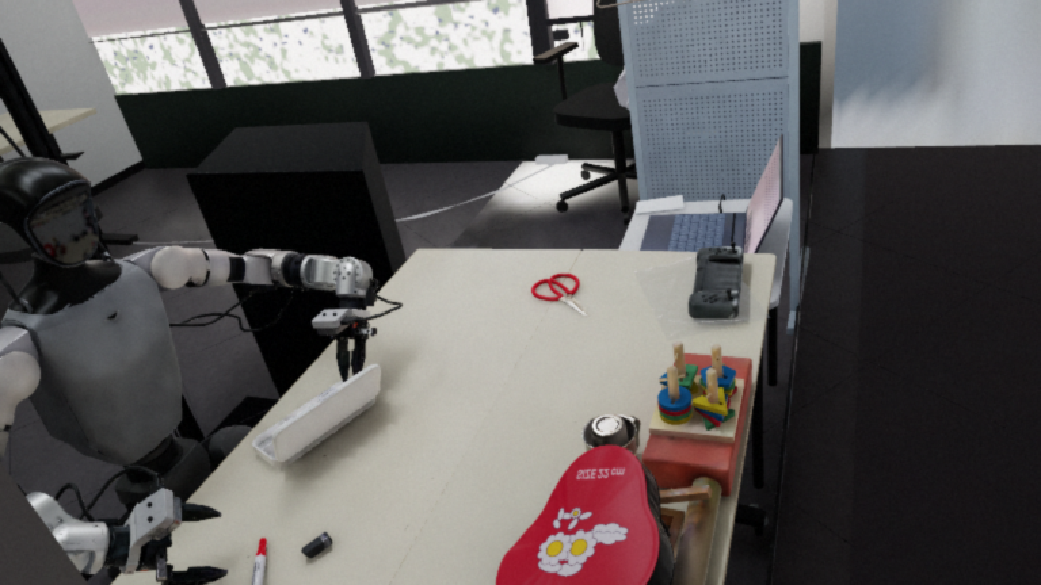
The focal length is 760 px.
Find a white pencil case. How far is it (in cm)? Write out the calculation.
Pixel: (336, 405)
Opposite edges: (262, 457), (379, 378)
Span in pixels = sqrt((379 - 262)**2 + (457 - 378)**2) = 141 px
True span ~ 21.9 cm
Distance from the camera = focal length * true span / span in pixels = 760 * 21.9 / 141 = 118.0 cm
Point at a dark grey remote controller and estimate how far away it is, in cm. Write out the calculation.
Pixel: (713, 274)
Opposite edges: (695, 278), (741, 282)
Span in pixels = sqrt((741 - 695)**2 + (282 - 278)**2) = 46 px
True span ~ 8.1 cm
Distance from the camera = focal length * true span / span in pixels = 760 * 8.1 / 46 = 133.8 cm
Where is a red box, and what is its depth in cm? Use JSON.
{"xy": [660, 454], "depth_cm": 101.3}
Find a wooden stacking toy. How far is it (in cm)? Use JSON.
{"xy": [721, 434], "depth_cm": 101.0}
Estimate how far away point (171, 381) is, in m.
1.236
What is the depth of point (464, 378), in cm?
131.8
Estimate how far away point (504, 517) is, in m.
1.032
